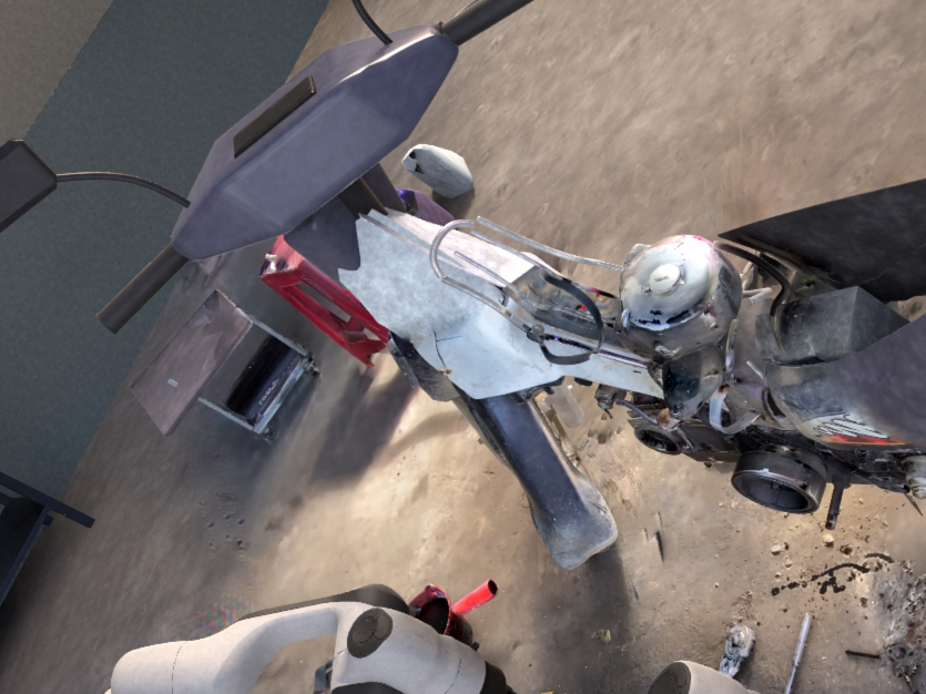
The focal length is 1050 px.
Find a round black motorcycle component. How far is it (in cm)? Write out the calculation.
Location: (792, 468)
Edges: (736, 462), (823, 491)
Size in pixels = sqrt((823 - 736)^2 + (491 - 462)^2) = 92 px
Actual size ≈ 10.6 cm
Depth = focal length * actual size / size in pixels = 1050 * 10.6 / 92 = 121.0 cm
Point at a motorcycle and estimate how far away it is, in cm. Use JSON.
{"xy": [867, 248], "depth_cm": 103.2}
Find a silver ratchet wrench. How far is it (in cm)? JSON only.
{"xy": [739, 649], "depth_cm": 154.3}
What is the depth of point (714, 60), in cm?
250.6
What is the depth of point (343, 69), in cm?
117.0
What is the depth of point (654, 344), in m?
1.186
